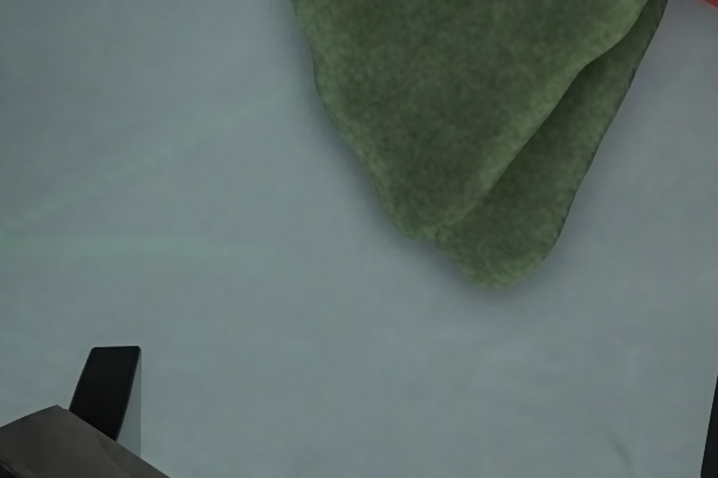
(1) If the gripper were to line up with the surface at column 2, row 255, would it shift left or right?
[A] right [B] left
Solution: B
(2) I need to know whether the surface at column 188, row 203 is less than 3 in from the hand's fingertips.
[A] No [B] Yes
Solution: A
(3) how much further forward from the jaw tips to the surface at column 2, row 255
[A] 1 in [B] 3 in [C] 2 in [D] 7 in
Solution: B
